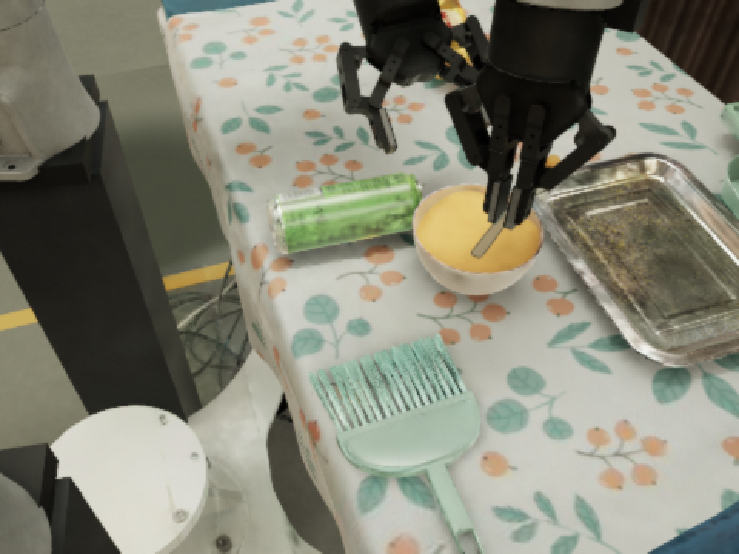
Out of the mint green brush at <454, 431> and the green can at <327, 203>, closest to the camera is the mint green brush.
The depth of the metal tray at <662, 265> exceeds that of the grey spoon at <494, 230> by 12 cm.
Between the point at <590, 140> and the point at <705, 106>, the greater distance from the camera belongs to the point at <705, 106>.
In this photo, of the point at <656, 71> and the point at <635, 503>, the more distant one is the point at <656, 71>.
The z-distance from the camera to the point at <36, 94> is 70 cm.
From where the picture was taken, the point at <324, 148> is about 79 cm away.
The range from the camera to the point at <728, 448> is 54 cm.
